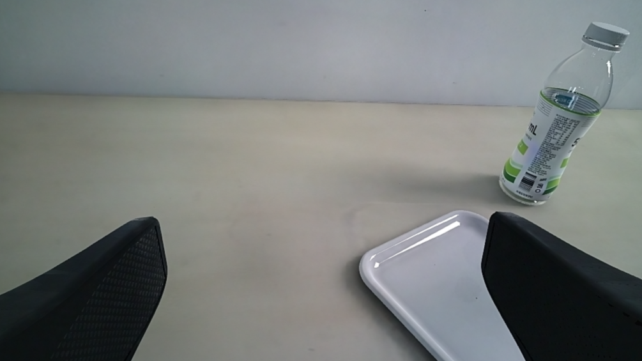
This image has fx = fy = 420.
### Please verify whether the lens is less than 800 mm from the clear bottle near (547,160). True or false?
True

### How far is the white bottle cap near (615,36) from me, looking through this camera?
Close to 439 mm.

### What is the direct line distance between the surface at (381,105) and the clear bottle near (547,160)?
I'd say 305 mm.

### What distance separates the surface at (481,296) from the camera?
412 mm.

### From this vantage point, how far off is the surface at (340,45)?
672 mm, roughly.

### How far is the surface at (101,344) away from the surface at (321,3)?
~611 mm

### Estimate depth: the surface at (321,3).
That's 625 mm.

